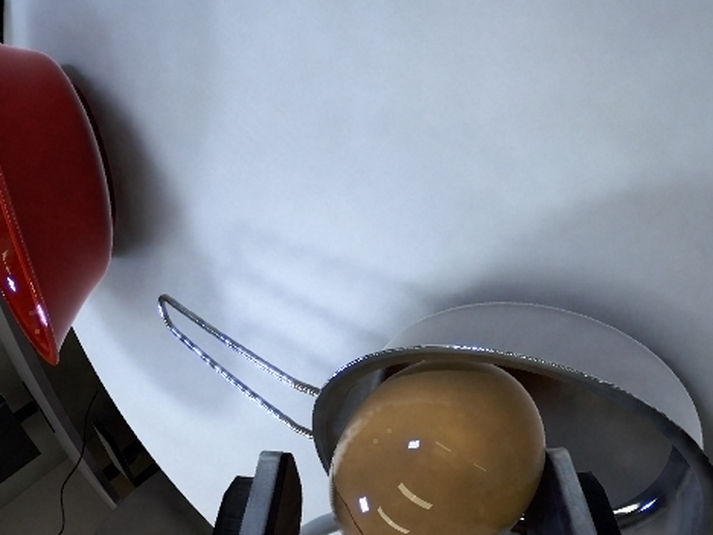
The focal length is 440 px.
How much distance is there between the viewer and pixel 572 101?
66mm

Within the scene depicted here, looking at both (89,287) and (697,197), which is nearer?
(697,197)

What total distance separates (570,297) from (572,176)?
0.085 ft

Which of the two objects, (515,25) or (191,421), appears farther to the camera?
(191,421)

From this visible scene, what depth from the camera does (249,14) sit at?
95 millimetres

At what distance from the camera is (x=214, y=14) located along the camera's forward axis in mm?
101

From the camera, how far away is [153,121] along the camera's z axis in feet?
0.443

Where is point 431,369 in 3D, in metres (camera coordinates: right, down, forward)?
(0.014, 0.020, 0.083)

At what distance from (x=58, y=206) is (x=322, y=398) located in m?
0.115

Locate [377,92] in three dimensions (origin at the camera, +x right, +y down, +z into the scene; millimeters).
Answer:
(4, -36, 86)

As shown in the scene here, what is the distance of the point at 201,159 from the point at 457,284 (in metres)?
0.085

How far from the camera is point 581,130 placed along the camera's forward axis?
0.222ft

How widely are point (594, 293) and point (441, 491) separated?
0.158 feet

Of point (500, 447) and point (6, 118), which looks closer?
point (500, 447)

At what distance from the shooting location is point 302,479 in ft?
0.640

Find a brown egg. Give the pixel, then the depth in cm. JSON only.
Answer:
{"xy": [409, 451], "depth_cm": 7.2}

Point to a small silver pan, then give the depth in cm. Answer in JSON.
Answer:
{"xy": [672, 474], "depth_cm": 8.4}

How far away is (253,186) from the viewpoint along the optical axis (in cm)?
12.0

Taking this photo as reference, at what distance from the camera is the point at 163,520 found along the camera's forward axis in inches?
45.17
